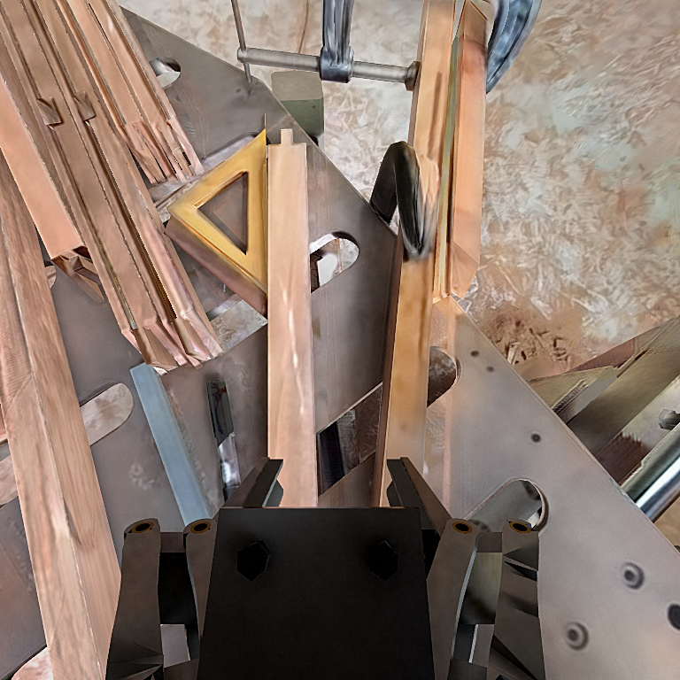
1. Distance between end-effector fingertips and the yellow triangle square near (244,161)?
307 millimeters
2. In a straight line, how far is the long wooden strip near (54,117) from the fingertips?
433 millimeters
3. Hey, is the hand aimed at the light brown wooden strip near (286,336) to within about 40 millimeters?
no
